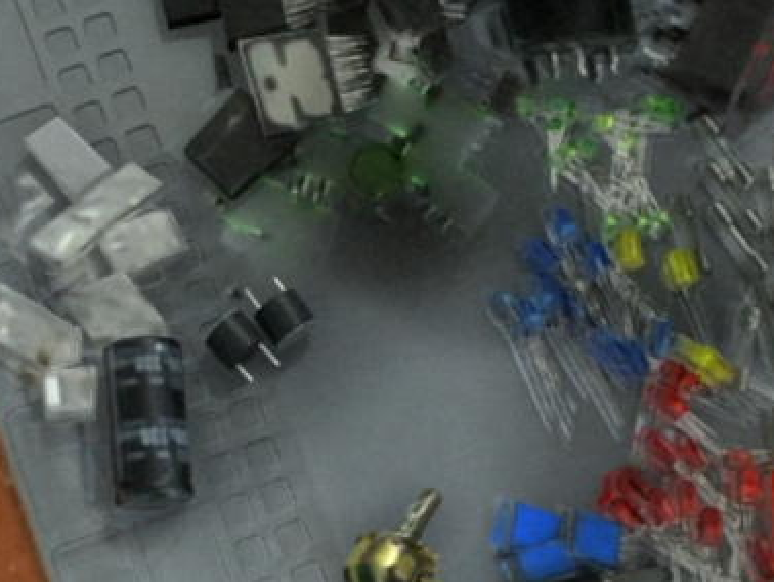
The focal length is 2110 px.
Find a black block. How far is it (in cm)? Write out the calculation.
Position in the image: (230, 148)
Endpoints: (213, 116), (270, 170)
Span in the image = √((270 - 213)² + (170 - 116)²) = 79 px
Actual span ≈ 1.9 cm
Distance = focal length · actual span / span in the image = 2110 · 1.9 / 79 = 50.7 cm
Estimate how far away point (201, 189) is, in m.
0.51
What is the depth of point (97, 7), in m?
0.52
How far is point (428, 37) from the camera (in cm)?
51.3
